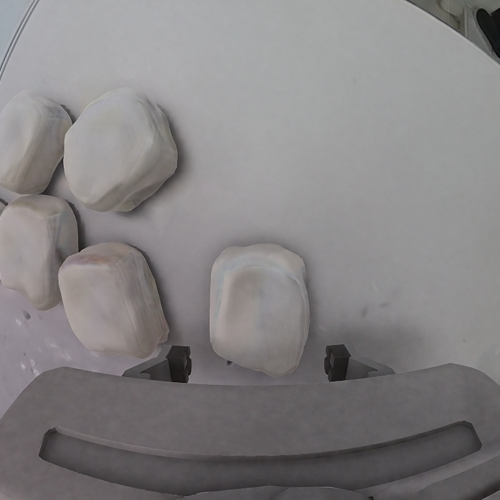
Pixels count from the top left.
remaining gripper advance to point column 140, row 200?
6.1 centimetres

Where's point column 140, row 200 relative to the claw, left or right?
left

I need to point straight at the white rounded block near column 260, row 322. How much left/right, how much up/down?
0.2 centimetres right; 0.5 centimetres up

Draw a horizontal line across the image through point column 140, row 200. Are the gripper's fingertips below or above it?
below

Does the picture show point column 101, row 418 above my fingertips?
no

